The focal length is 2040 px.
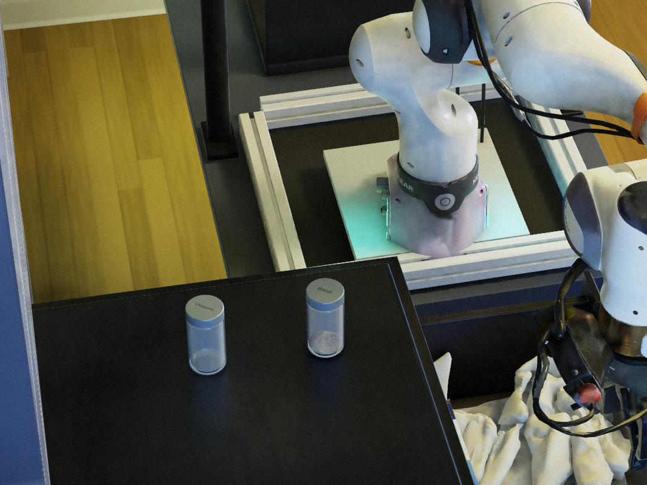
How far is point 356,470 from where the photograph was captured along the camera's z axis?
2272 mm

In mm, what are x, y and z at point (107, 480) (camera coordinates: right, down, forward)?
(-240, 264, 2263)

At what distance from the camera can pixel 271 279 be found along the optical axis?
2519mm

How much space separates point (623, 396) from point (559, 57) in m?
0.38

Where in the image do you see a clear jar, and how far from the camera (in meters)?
(203,356), 2.365 meters

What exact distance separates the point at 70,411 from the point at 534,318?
54.8 cm

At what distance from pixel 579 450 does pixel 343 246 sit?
0.76 meters

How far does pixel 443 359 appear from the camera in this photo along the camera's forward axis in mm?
2549

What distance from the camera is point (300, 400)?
7.732ft

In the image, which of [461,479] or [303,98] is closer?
[461,479]

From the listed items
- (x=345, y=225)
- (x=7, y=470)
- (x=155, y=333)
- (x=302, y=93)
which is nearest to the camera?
(x=7, y=470)

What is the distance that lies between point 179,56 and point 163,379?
45.35 inches

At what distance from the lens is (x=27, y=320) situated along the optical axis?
5.482ft

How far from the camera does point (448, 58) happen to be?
2.45 m

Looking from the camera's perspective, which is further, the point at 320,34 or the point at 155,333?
the point at 320,34

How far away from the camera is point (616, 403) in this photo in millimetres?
2323

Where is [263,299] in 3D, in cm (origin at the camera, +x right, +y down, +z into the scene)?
(-7.3, 7.0, 249.1)

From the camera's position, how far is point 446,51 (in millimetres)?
2443
